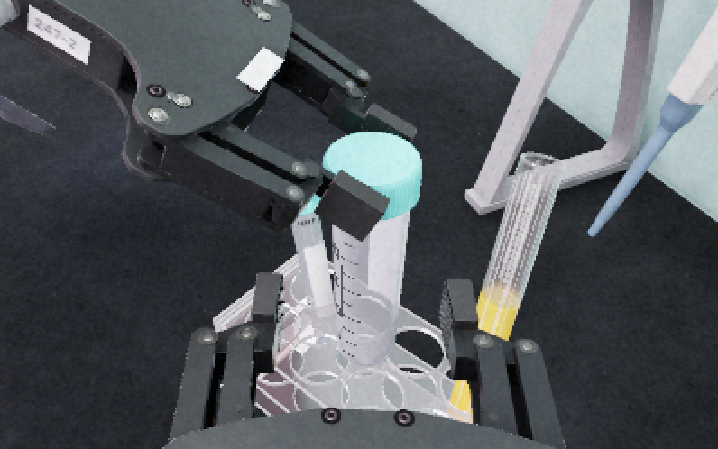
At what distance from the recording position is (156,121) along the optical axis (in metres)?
0.159

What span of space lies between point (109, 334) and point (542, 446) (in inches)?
13.44

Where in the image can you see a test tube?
(518,246)

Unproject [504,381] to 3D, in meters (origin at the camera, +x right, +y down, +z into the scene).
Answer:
(0.036, 0.039, 0.149)

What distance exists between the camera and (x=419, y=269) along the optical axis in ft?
1.479

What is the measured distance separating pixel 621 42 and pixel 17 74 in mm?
630

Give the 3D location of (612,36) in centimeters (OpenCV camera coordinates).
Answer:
(22.7, -16.8, 55.1)

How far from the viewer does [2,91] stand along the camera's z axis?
0.635 metres

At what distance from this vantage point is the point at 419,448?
0.420ft

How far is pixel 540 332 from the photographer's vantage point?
1.343ft

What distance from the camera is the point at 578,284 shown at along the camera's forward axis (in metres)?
0.444

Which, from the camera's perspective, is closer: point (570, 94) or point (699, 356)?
point (699, 356)

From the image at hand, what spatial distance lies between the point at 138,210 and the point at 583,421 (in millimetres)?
371

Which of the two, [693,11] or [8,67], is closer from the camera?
[693,11]

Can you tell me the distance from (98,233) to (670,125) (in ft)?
1.340

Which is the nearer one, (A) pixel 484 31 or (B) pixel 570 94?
(B) pixel 570 94

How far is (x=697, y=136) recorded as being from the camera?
50.1cm

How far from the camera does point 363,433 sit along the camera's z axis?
0.130 metres
